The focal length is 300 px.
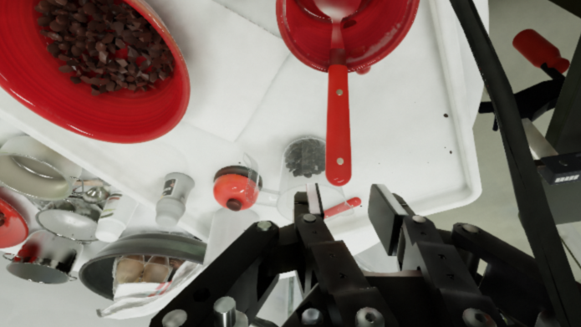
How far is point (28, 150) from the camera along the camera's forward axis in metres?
0.368

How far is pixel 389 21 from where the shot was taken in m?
0.216

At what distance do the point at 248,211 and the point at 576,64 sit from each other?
43.1 cm

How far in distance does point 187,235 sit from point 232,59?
1.292 feet

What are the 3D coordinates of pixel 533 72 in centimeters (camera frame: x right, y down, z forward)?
(93.0, -35.0, 110.6)

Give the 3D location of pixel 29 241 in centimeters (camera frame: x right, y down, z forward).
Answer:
(-46.0, 13.6, 53.6)

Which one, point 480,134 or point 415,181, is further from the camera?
point 480,134

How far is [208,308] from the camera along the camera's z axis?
0.262ft

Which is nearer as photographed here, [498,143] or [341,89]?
[341,89]

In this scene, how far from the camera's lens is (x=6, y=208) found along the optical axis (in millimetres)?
469

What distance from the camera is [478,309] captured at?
2.81 inches

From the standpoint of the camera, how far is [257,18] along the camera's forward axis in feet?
0.884

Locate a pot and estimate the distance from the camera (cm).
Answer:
[35,162], 42.0 cm

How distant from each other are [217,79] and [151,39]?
71mm

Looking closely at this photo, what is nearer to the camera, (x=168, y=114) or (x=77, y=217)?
(x=168, y=114)

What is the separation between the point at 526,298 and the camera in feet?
0.313

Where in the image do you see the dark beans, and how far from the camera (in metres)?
(119, 74), 0.295 metres

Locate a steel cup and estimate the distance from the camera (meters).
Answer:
[34, 258], 0.514 meters

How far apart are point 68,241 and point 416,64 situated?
0.644m

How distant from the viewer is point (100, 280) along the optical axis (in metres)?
0.638
